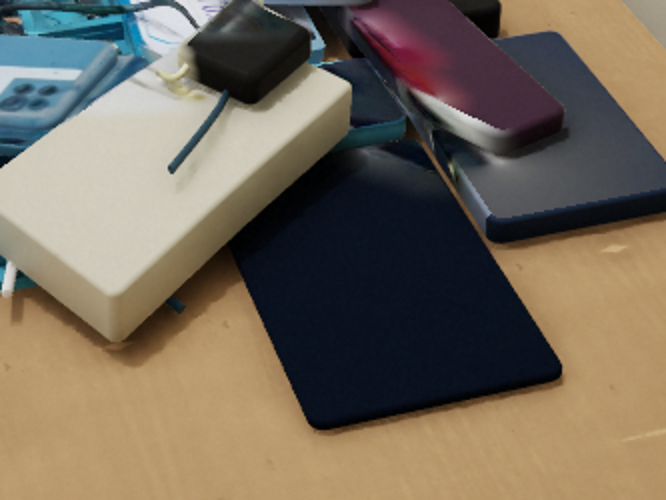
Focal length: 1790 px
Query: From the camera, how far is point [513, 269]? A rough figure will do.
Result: In this image, the depth of point [513, 269] is roughly 69 cm.
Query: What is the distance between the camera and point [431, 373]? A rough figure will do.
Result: The distance from the camera to point [431, 373] comes out to 64 cm.
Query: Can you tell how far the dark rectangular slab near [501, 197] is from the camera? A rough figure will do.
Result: In camera coordinates, the dark rectangular slab near [501, 197] has a depth of 71 cm.
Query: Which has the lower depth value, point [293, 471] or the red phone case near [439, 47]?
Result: Measured from the camera, the closer of point [293, 471] and the red phone case near [439, 47] is point [293, 471].
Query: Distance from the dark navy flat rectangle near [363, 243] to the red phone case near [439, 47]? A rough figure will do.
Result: In the real scene, the red phone case near [439, 47] and the dark navy flat rectangle near [363, 243] are separated by 12 cm, point to point.
